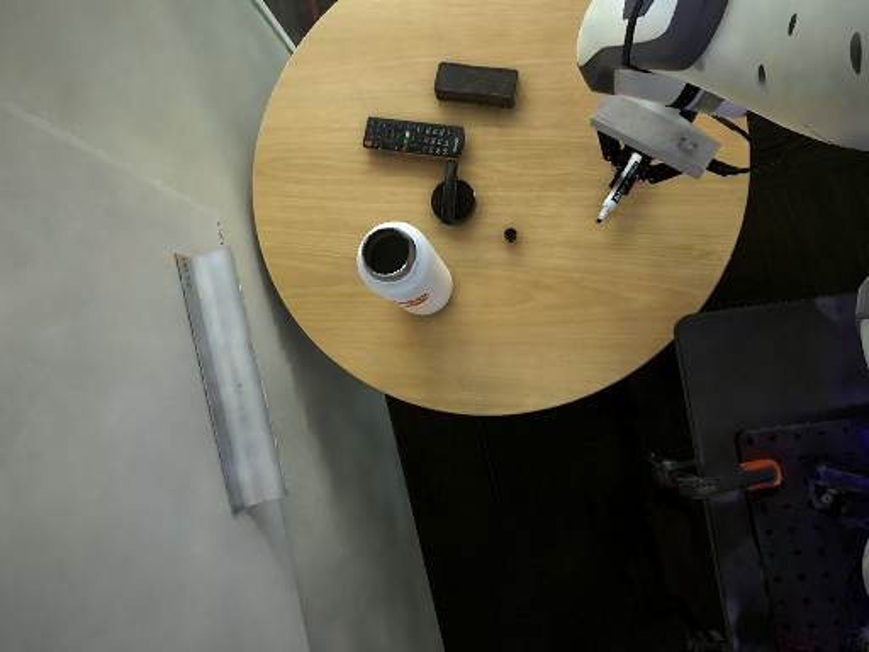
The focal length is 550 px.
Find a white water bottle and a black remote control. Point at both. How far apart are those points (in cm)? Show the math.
White water bottle: pixel (411, 287), depth ≈ 64.2 cm
Black remote control: pixel (381, 136), depth ≈ 85.3 cm
Gap across the image ≈ 25.6 cm
Depth gap = 85.3 - 64.2 = 21.1 cm
Distance = √(gap across the image² + depth gap²) = √(25.6² + 21.1²) = 33.2 cm
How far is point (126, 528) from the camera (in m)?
0.460
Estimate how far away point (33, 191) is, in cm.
46.0
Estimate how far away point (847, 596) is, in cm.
59.8
